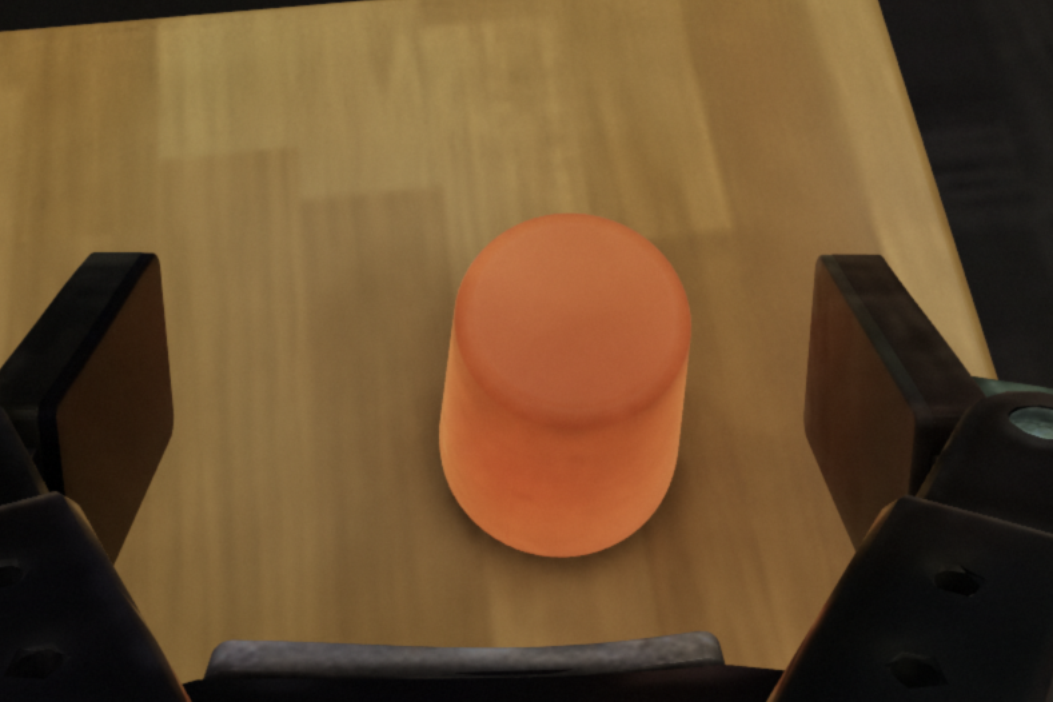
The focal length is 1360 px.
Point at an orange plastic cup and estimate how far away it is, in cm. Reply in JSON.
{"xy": [566, 383], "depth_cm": 18.3}
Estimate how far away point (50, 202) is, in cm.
25.8
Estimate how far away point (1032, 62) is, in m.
1.180
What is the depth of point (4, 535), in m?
0.079
